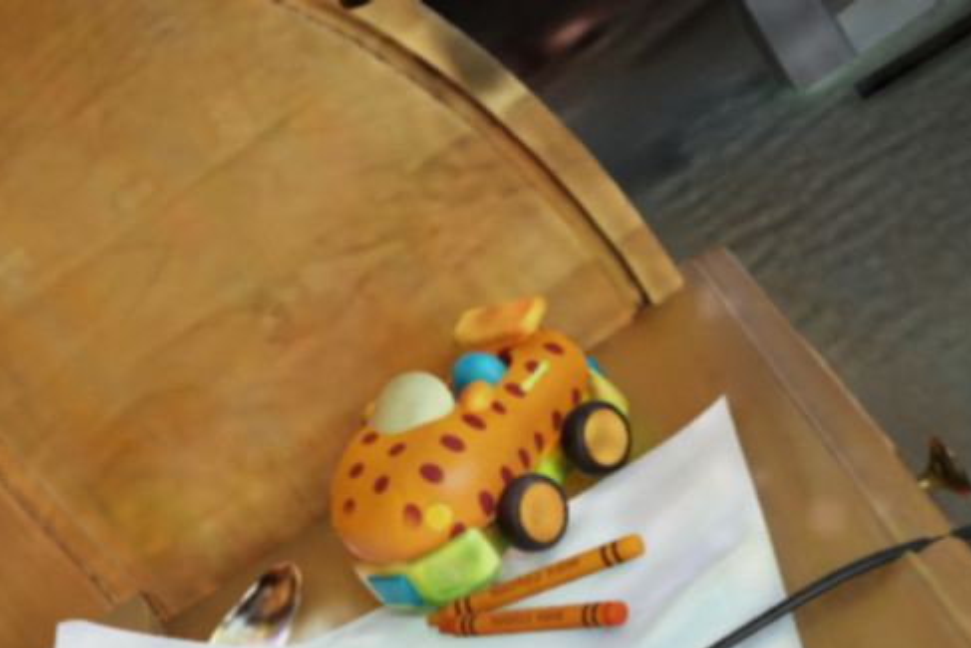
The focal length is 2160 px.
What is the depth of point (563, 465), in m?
0.802
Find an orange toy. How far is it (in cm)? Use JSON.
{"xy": [481, 495], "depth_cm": 76.4}
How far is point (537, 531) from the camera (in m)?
0.765
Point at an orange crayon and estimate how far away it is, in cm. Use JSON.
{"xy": [571, 569], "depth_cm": 73.6}
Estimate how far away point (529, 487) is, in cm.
76.6
